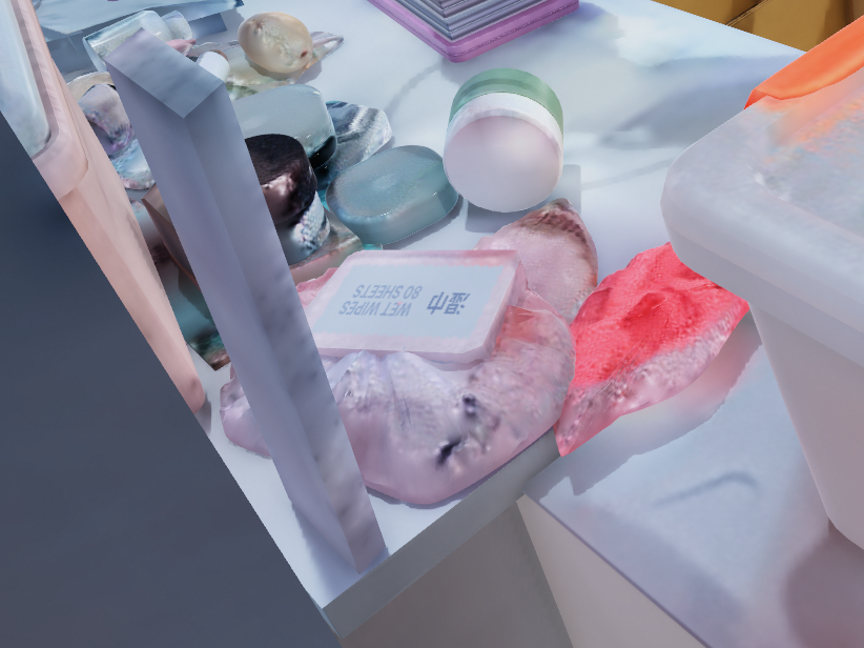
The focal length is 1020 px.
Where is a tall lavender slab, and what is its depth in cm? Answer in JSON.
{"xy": [171, 96], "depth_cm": 29.2}
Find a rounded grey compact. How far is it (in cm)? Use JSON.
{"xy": [393, 183], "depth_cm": 58.7}
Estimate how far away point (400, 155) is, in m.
0.607
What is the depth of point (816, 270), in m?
0.282
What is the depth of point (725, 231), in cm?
30.3
